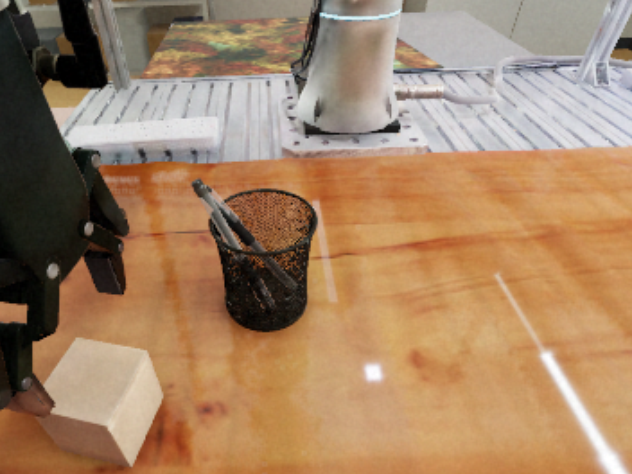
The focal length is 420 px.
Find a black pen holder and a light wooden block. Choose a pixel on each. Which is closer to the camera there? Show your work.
Black pen holder: pixel (254, 322), depth ≈ 39.9 cm
Light wooden block: pixel (97, 383), depth ≈ 28.5 cm
Comparison: 28.5 < 39.9
Answer: light wooden block
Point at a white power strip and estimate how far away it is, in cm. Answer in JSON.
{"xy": [196, 135], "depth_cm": 64.3}
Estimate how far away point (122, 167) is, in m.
0.634
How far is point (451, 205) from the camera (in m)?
0.533
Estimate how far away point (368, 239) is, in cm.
48.8
